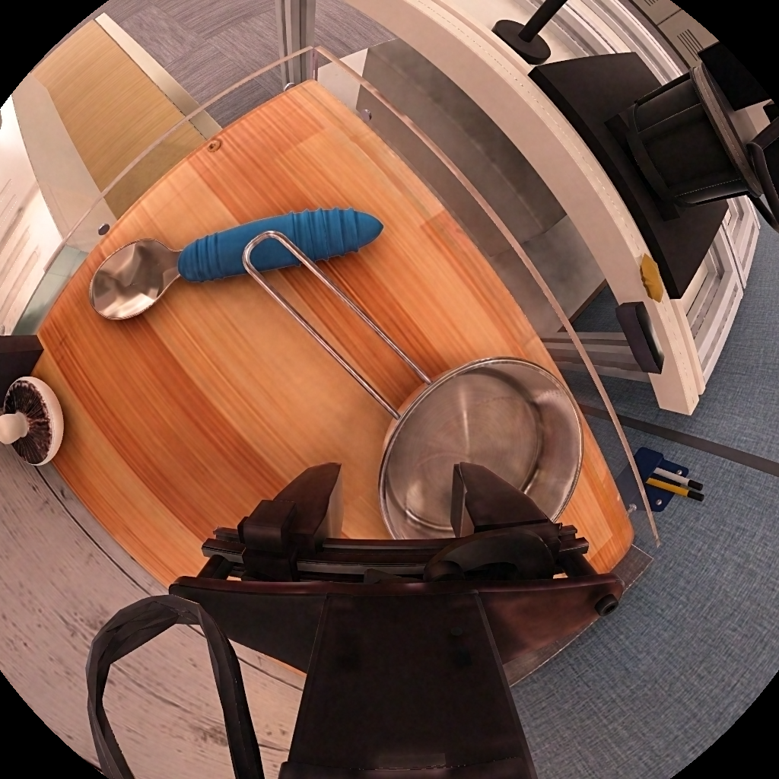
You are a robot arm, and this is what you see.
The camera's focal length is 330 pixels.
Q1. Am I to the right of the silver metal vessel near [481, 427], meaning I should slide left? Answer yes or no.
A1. No

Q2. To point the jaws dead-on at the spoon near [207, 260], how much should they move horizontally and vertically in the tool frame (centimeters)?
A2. In the tool frame, pointing the fingers straight at the spoon near [207, 260] calls for a shift of 7.6 cm to the left and 8.8 cm up.

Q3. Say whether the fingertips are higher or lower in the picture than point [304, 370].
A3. The fingertips are lower in the picture.

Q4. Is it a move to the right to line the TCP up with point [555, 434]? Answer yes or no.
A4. Yes

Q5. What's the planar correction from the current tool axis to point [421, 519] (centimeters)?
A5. To line the gripper up with point [421, 519] in its own frame, it should move 1.4 cm to the right and 3.7 cm down.

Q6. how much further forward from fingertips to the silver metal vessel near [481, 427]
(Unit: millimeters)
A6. 44 mm more.

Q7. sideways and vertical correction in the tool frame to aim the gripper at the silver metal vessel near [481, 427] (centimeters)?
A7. Shift 4.3 cm to the right and 1.1 cm up.

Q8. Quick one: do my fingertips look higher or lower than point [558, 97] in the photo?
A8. The fingertips are lower in the photo.

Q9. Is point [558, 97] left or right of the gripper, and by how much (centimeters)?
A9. About 11.3 cm to the right.

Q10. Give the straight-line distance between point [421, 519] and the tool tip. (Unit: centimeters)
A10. Close to 5.4 cm.

